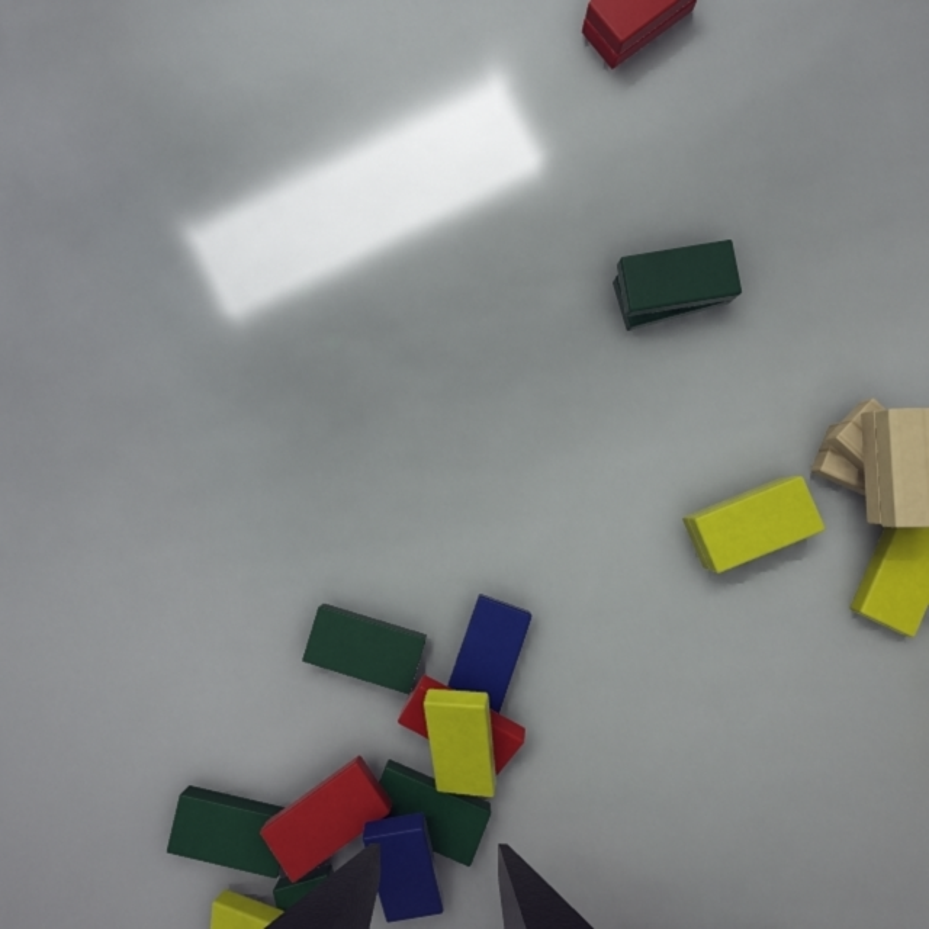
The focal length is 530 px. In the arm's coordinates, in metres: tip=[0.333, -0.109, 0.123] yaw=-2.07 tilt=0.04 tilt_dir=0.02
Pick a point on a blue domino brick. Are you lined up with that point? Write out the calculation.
Blue domino brick: at (418, 891)
Spot straight below the gripper: (447, 780)
Offset right in the picture ~ -0.010 m
Offset up in the picture ~ -0.038 m
Picture right, in the arm's axes = (cos(yaw), sin(yaw)) = (cos(-2.07), sin(-2.07)) = (-0.479, -0.878)
Picture up, in the arm's axes = (-sin(yaw), cos(yaw)) = (0.878, -0.479)
Move = offset right * picture right + offset up * picture up = -0.010 * (-0.479, -0.878) + (-0.038) * (0.878, -0.479) = (-0.029, 0.027) m
Goal = tip + move = (0.333, -0.109) + (-0.029, 0.027) = (0.304, -0.082) m
Length of the move = sqrt((-0.029)**2 + 0.027**2) = 0.040 m
Lined up (within 0.02 m)? 0.040 >= 0.02, so no
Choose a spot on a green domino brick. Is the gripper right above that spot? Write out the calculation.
Green domino brick: at (356, 658)
Spot straight below the gripper: (447, 780)
Offset right in the picture ~ -0.034 m
Offset up in the picture ~ 0.042 m
Picture right, in the arm's axes = (cos(yaw), sin(yaw)) = (cos(-2.07), sin(-2.07)) = (-0.479, -0.878)
Picture up, in the arm's axes = (-sin(yaw), cos(yaw)) = (0.878, -0.479)
Move = offset right * picture right + offset up * picture up = -0.034 * (-0.479, -0.878) + 0.042 * (0.878, -0.479) = (0.053, 0.010) m
Goal = tip + move = (0.333, -0.109) + (0.053, 0.010) = (0.386, -0.099) m
Length of the move = sqrt(0.053**2 + 0.010**2) = 0.054 m
Lined up (within 0.02 m)? 0.054 >= 0.02, so no
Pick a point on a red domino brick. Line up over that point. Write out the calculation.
Red domino brick: at (299, 831)
Spot straight below the gripper: (447, 780)
Offset right in the picture ~ -0.052 m
Offset up in the picture ~ -0.016 m
Picture right, in the arm's axes = (cos(yaw), sin(yaw)) = (cos(-2.07), sin(-2.07)) = (-0.479, -0.878)
Picture up, in the arm's axes = (-sin(yaw), cos(yaw)) = (0.878, -0.479)
Move = offset right * picture right + offset up * picture up = -0.052 * (-0.479, -0.878) + (-0.016) * (0.878, -0.479) = (0.011, 0.053) m
Goal = tip + move = (0.333, -0.109) + (0.011, 0.053) = (0.344, -0.056) m
Length of the move = sqrt(0.011**2 + 0.053**2) = 0.054 m
Lined up already (within 0.02 m)? 0.054 >= 0.02, so no
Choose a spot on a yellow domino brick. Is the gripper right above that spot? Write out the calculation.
Yellow domino brick: at (767, 520)
Spot straight below the gripper: (447, 780)
Offset right in the picture ~ 0.115 m
Offset up in the picture ~ 0.092 m
Picture right, in the arm's axes = (cos(yaw), sin(yaw)) = (cos(-2.07), sin(-2.07)) = (-0.479, -0.878)
Picture up, in the arm's axes = (-sin(yaw), cos(yaw)) = (0.878, -0.479)
Move = offset right * picture right + offset up * picture up = 0.115 * (-0.479, -0.878) + 0.092 * (0.878, -0.479) = (0.026, -0.145) m
Goal = tip + move = (0.333, -0.109) + (0.026, -0.145) = (0.359, -0.254) m
Length of the move = sqrt(0.026**2 + (-0.145)**2) = 0.147 m
Lined up (within 0.02 m)? 0.147 >= 0.02, so no
